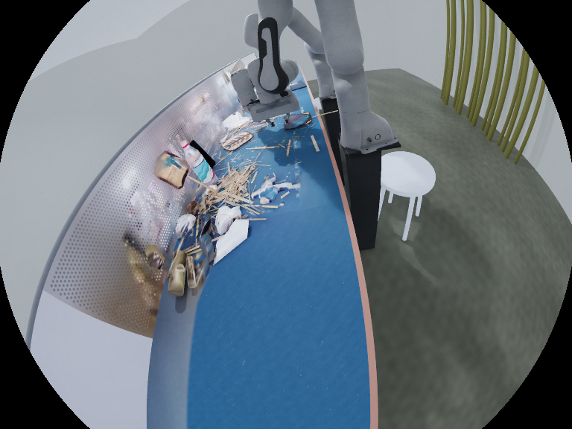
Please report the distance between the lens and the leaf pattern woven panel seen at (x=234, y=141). 992 millimetres
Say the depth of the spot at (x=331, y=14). 323 millimetres
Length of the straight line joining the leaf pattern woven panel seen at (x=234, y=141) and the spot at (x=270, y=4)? 719 millimetres
